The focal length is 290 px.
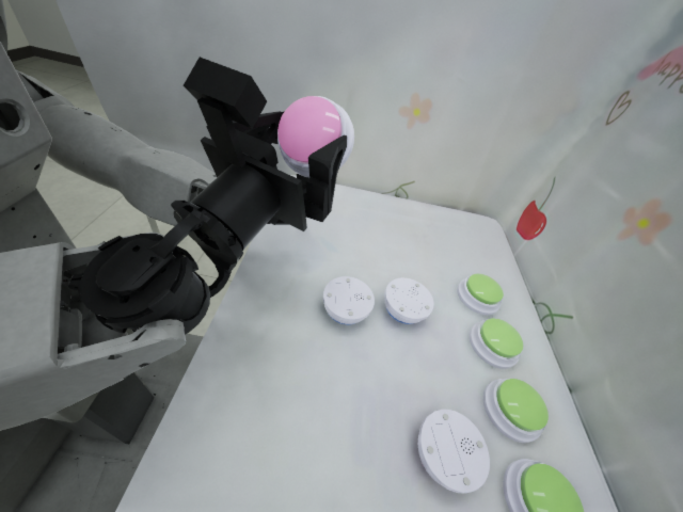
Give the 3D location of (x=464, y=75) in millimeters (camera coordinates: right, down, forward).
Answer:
(244, -358, 582)

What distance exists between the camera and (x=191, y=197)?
492 mm

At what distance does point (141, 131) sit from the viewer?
0.778 meters

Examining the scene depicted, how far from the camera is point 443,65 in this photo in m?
0.574

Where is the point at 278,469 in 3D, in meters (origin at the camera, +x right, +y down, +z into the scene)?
(-0.076, 0.257, 0.352)

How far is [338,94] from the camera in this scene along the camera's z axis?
2.083 ft

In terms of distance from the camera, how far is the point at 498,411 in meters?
0.423

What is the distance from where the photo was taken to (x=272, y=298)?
517mm

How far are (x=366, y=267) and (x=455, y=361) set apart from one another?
0.237 meters

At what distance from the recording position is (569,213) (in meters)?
0.573

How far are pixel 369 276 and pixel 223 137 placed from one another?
1.403 ft

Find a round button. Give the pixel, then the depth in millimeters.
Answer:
(443,431), 374 millimeters

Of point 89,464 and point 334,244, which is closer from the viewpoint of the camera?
point 334,244

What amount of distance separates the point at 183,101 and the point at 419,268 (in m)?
0.676

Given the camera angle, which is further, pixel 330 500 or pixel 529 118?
pixel 529 118

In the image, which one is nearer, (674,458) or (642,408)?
(674,458)

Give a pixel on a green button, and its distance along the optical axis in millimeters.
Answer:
(517, 410), 413 millimeters

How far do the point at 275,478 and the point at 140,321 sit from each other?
27.9 cm

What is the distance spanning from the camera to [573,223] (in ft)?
1.834
